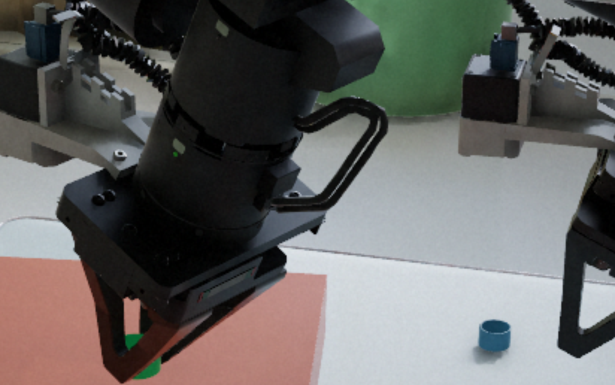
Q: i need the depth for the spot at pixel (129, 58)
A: 93.7 cm
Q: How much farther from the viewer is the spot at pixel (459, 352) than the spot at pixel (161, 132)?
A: 44.1 cm
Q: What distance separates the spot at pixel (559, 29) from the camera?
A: 110.0 cm
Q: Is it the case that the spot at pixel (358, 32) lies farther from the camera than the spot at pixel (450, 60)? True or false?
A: False
